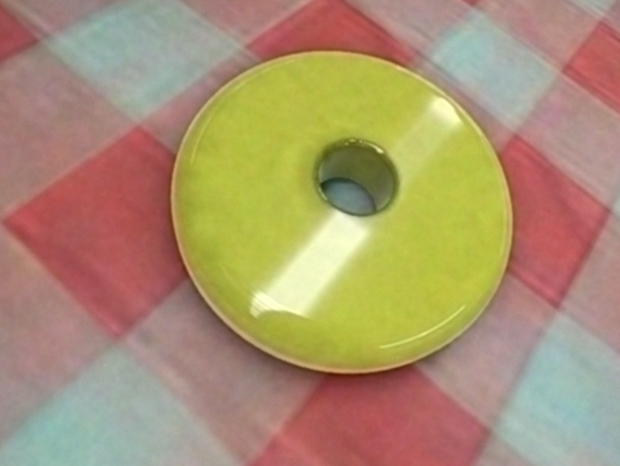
Question: how wide the yellow green disc at pixel (378,283) is, in cm?
Answer: 6.3 cm

